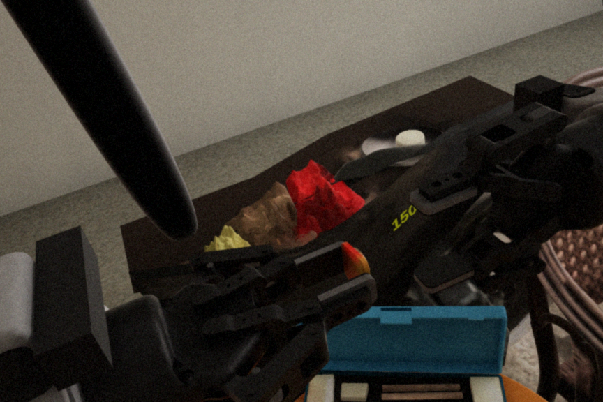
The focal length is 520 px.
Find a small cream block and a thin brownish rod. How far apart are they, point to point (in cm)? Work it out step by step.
Small cream block: at (358, 394), depth ≈ 47.9 cm
Thin brownish rod: at (442, 387), depth ≈ 47.2 cm
Gap in the image plane ≈ 7.7 cm
Depth gap = 47.9 − 47.2 = 0.7 cm
Straight-line distance = √(gap in the image plane² + depth gap²) = √(7.7² + 0.7²) = 7.7 cm
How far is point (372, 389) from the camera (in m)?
0.486
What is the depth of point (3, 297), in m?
0.239
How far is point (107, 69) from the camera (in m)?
0.631
